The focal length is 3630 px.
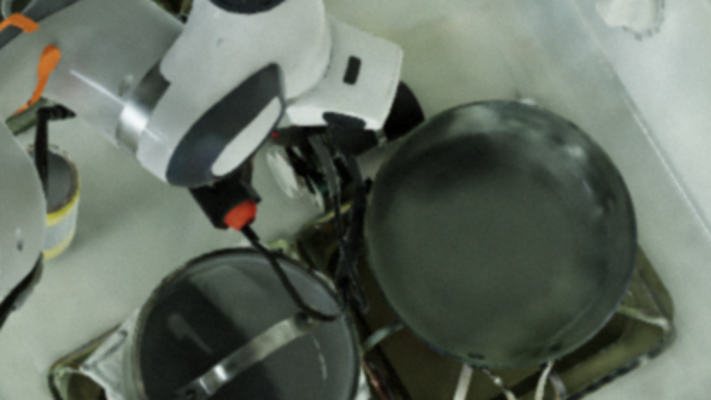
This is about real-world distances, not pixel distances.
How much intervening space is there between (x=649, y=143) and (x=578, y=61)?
0.283 ft

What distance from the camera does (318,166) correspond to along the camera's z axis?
2.672m

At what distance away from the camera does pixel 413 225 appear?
9.054 ft

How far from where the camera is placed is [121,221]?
277.8cm

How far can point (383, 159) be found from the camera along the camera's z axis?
9.225ft

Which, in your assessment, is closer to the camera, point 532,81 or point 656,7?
point 656,7

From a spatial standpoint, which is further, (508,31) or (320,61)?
(508,31)

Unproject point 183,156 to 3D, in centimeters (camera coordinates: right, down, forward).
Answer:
(-11.7, -3.0, 246.8)

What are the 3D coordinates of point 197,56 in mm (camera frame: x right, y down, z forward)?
(-107, -98, 2461)

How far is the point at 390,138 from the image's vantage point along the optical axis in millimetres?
2785

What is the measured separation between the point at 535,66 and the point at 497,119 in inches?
3.81

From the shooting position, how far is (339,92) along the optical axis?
257.7cm

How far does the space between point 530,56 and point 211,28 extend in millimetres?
454

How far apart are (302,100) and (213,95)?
12.2 centimetres

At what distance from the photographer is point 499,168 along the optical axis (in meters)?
2.777

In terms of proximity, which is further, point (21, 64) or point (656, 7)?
point (656, 7)

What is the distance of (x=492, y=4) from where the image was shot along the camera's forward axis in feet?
9.355
